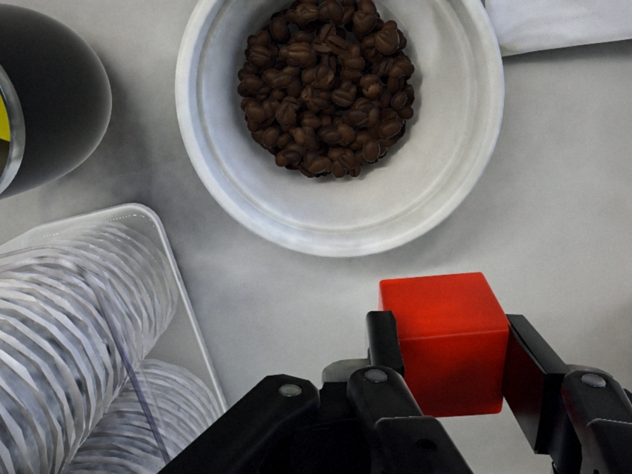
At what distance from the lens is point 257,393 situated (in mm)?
115

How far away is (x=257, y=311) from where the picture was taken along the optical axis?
368 mm

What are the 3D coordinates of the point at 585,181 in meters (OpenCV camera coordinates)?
(0.156, -0.032, 0.327)

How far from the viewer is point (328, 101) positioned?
296 mm

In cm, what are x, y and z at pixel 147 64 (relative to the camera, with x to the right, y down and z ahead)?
(-9.5, -9.7, 31.9)

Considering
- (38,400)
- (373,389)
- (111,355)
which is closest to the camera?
(373,389)

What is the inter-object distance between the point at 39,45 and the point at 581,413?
247 mm

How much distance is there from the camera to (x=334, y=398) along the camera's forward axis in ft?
0.404

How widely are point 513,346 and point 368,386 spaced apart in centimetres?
5.2

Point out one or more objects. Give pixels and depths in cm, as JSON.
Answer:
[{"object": "coffee beans", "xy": [358, 49], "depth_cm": 28.4}, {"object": "clear plastic cup holder", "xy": [135, 300], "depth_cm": 28.8}]

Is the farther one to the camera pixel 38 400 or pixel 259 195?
pixel 259 195

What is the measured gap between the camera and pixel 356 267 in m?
0.353

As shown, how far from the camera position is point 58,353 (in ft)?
0.772

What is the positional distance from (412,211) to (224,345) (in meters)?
0.165

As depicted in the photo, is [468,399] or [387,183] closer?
[468,399]

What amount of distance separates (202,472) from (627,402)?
83mm

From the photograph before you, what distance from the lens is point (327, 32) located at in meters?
0.283

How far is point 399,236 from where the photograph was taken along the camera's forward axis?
0.284m
